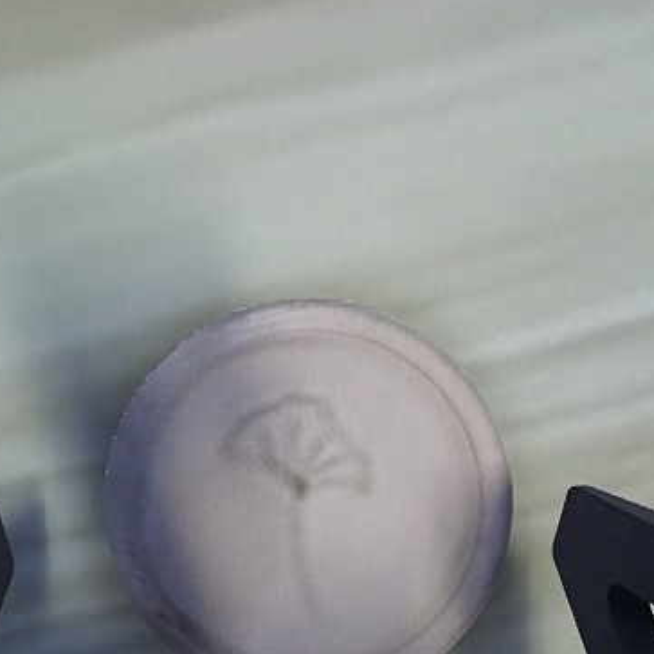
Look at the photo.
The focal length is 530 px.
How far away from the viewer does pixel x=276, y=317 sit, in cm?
10.1 cm

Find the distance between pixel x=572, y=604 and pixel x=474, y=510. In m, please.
0.024 m

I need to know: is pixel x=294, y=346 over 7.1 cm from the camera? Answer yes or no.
Yes

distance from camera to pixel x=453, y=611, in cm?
9.9 cm

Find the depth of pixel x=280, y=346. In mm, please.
102 mm

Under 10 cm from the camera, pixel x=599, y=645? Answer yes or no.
Yes

